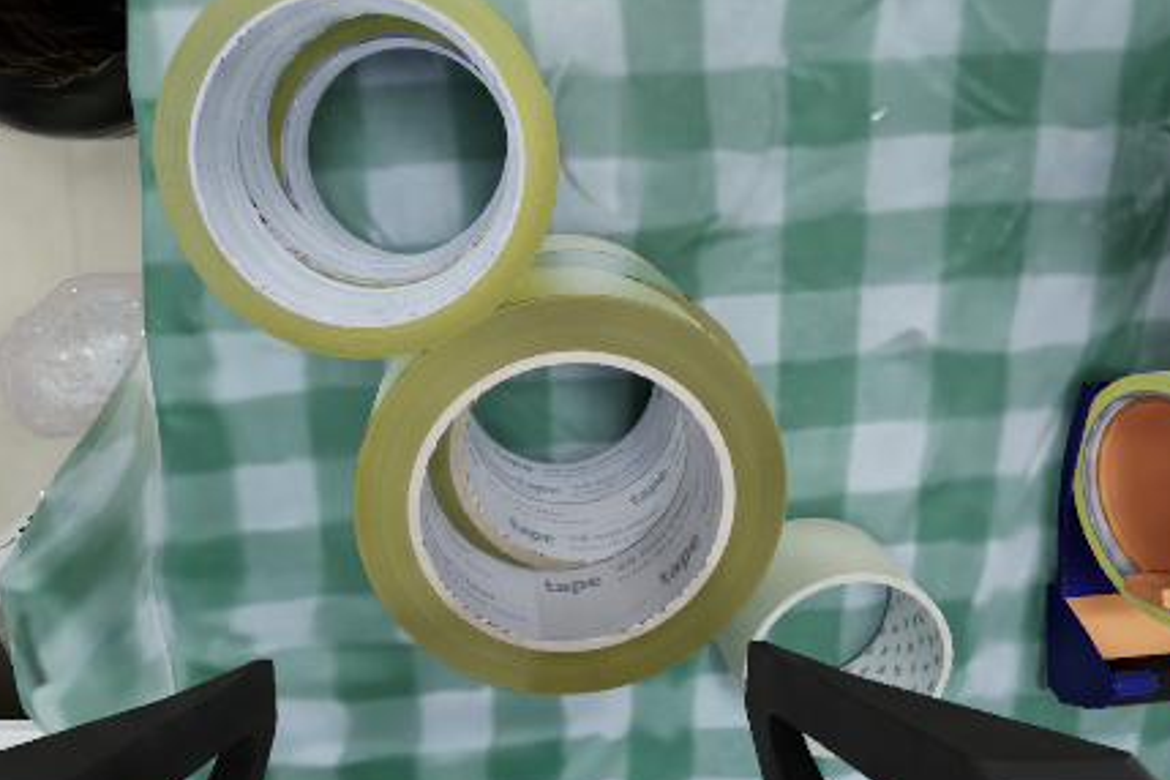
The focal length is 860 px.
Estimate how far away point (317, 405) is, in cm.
34.2
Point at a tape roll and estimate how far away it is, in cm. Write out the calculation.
Position in the image: (257, 17)
Endpoints: (152, 152), (559, 152)
Apparent span = 559 - 152 = 407 px
True span ≈ 9.2 cm
Depth = focal length × true span / apparent span = 860 × 9.2 / 407 = 19.4 cm
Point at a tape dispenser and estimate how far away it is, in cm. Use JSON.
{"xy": [1133, 484], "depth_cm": 35.3}
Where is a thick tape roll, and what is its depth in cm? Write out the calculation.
Position in the image: (688, 582)
Endpoints: (387, 608), (747, 373)
Apparent span = √((747 - 387)² + (608 - 373)²) = 430 px
True span ≈ 11.3 cm
Depth = focal length × true span / apparent span = 860 × 11.3 / 430 = 22.6 cm
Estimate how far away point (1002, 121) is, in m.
0.325
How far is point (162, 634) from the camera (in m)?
0.371
